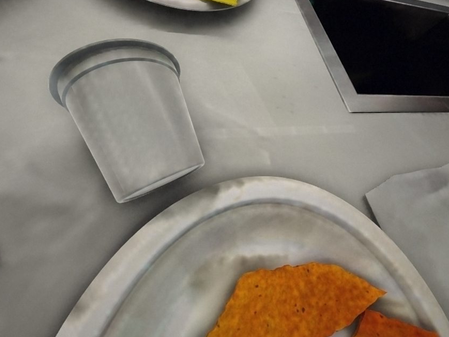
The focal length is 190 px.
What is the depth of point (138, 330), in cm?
6.2
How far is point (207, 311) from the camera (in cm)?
7.2
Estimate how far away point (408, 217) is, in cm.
10.9
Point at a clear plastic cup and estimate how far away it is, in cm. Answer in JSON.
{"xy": [141, 95], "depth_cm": 6.0}
